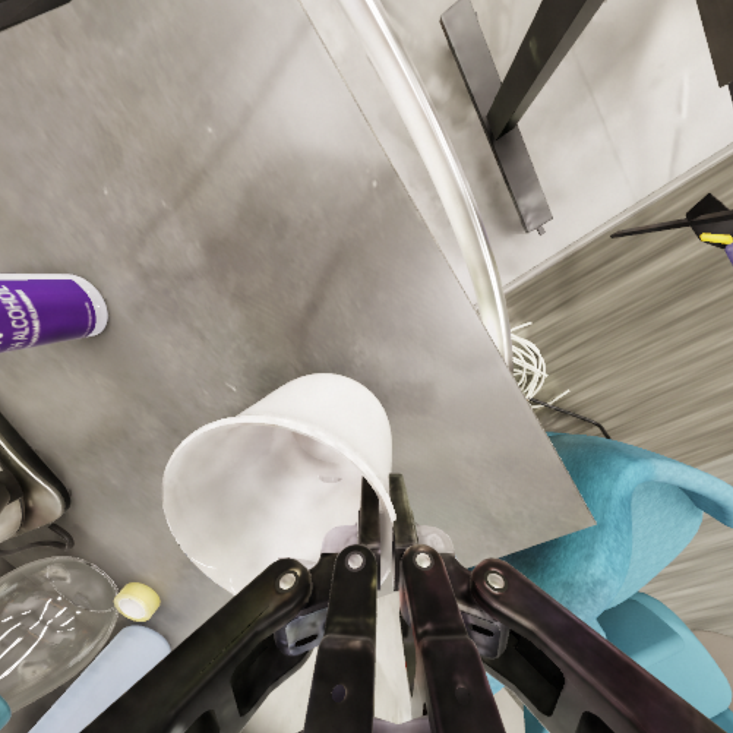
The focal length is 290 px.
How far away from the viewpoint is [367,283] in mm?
195

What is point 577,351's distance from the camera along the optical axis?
1.002 meters

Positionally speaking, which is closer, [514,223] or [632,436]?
[514,223]

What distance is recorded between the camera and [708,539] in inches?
44.52

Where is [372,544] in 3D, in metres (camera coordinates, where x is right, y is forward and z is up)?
(0.002, 0.087, -0.057)

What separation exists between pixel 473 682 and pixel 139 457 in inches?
12.62

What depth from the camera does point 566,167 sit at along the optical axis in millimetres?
867

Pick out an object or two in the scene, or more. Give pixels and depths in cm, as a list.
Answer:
- purple pump bottle [53, 310]: 19.1 cm

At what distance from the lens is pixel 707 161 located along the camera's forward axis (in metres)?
0.816

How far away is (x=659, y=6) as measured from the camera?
755 mm

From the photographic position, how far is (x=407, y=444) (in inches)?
8.87

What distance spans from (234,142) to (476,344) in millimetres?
198

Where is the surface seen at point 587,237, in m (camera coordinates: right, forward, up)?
(0.686, 0.903, 0.391)

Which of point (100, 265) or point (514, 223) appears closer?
point (100, 265)

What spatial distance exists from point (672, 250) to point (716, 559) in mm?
1316

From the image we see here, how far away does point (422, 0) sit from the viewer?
32.06 inches

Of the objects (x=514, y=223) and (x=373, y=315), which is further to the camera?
(x=514, y=223)

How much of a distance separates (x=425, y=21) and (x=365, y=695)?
126.6cm
